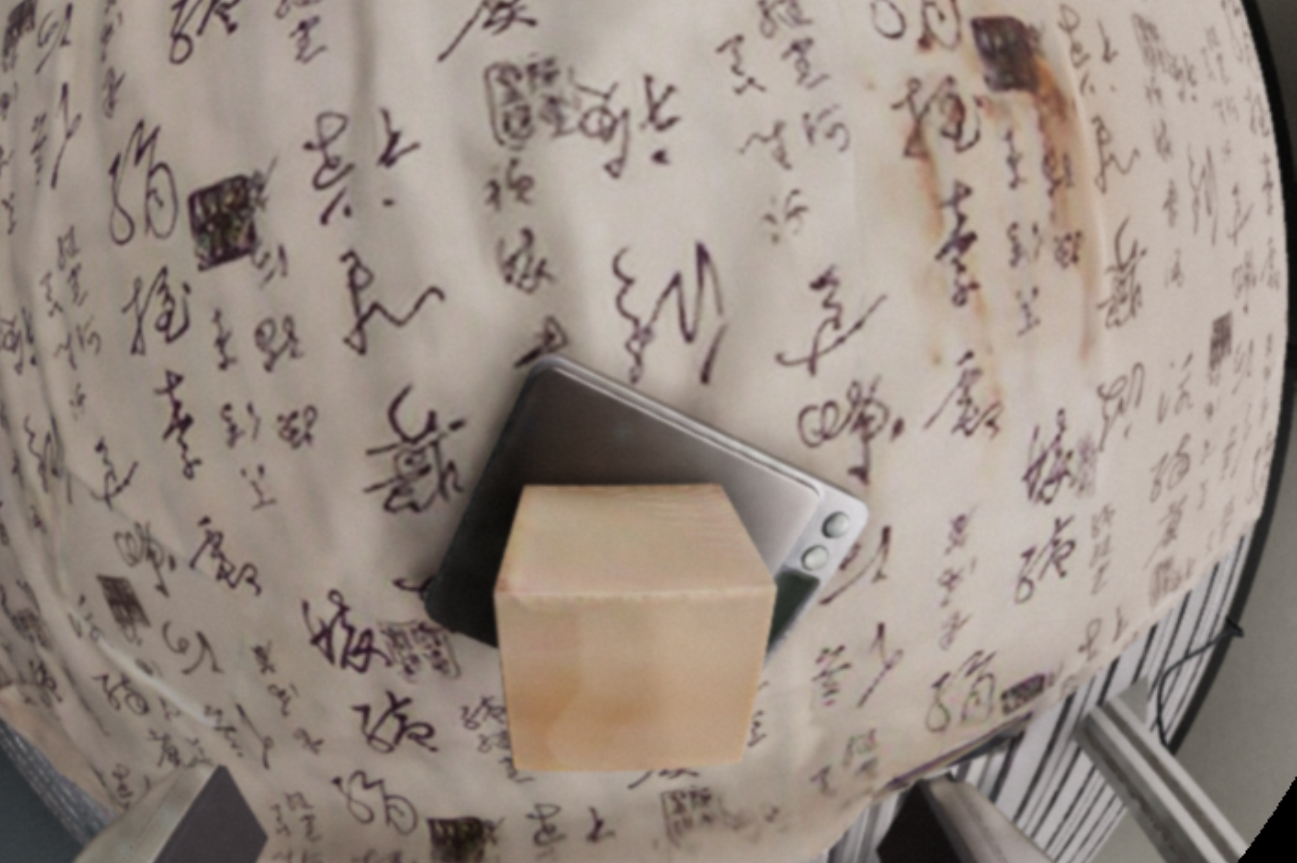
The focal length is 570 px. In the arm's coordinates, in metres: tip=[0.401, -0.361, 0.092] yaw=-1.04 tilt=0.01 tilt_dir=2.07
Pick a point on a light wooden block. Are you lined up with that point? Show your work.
Light wooden block: at (667, 597)
Spot straight below the gripper: (575, 635)
Offset right in the image ≈ 0.019 m
Offset up in the image ≈ 0.010 m
Image right, in the arm's axes = (cos(yaw), sin(yaw)) = (cos(-1.04), sin(-1.04)) = (0.506, -0.862)
Image up, in the arm's axes = (-sin(yaw), cos(yaw)) = (0.862, 0.506)
Move = offset right * image right + offset up * image up = 0.019 * (0.506, -0.862) + 0.010 * (0.862, 0.506) = (0.018, -0.011) m
New position = tip + move = (0.401, -0.361) + (0.018, -0.011) = (0.419, -0.372) m
Length of the move = sqrt(0.018^2 + (-0.011)^2) = 0.021 m
Lined up (within 0.02 m)? 0.021 >= 0.02, so no
